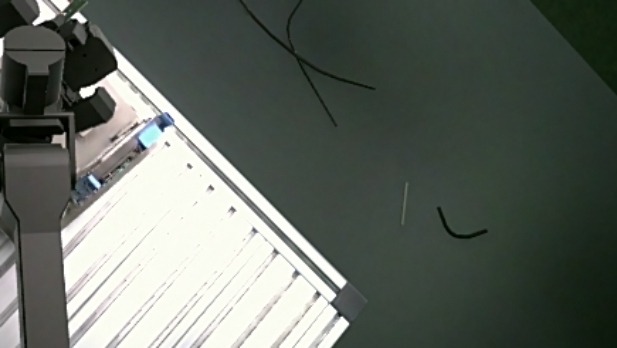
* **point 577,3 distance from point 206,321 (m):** 1.68
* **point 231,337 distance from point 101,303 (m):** 0.17
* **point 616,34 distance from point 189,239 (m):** 1.72
